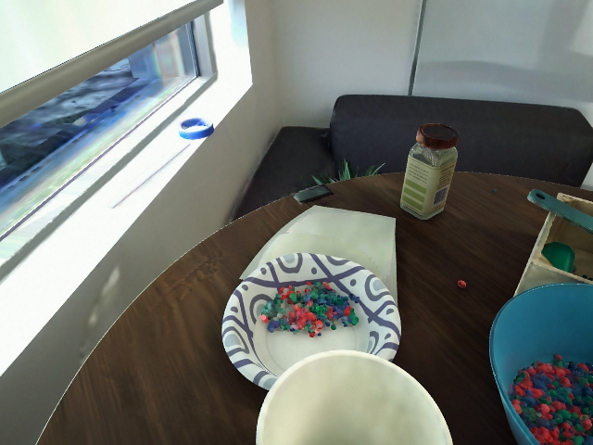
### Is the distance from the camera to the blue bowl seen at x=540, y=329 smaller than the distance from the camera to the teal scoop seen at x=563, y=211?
Yes.

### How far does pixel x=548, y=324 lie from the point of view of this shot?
~321 millimeters.

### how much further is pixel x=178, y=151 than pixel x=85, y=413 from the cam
~710 millimeters.

